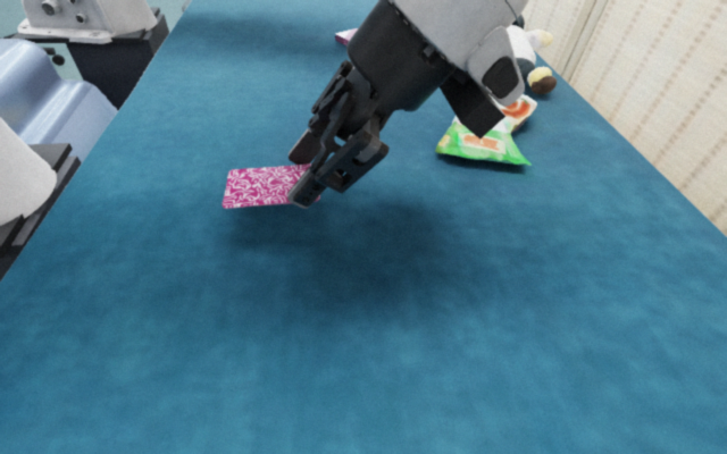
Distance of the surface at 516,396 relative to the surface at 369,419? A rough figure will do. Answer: Somewhere around 11 cm.
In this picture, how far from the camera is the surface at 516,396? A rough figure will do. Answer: The depth is 28 cm.
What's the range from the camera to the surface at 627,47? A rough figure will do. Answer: Roughly 67 cm from the viewpoint.
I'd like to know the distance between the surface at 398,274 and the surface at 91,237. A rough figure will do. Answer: They're about 29 cm apart.
